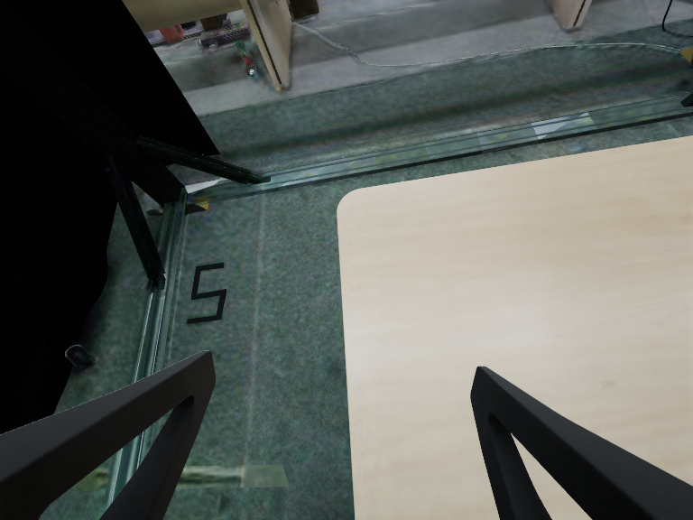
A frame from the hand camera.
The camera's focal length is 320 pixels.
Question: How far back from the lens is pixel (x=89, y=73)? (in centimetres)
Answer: 90.5 cm

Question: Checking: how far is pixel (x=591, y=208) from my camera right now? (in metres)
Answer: 0.290 m

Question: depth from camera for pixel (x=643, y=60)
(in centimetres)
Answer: 111.3 cm

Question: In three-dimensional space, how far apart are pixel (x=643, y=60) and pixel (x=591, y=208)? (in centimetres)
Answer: 131.1 cm

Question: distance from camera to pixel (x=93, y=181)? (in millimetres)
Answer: 1140 mm

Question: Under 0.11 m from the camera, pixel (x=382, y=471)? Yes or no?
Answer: no

